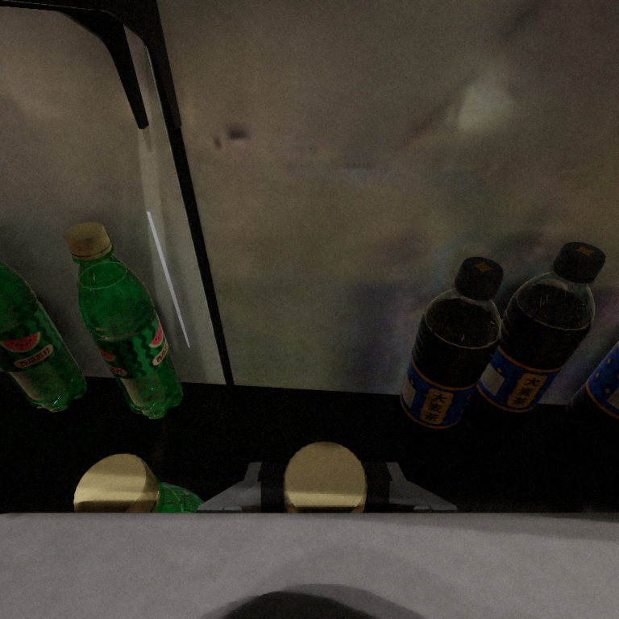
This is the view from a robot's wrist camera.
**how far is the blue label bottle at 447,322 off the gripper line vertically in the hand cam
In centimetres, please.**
Up: 4.7 cm.

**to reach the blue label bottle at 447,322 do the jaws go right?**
Yes.

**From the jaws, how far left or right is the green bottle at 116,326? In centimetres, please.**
Left: 17.7 cm.

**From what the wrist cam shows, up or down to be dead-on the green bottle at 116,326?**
Up.

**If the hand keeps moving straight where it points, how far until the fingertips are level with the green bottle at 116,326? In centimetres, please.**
18.7 cm.

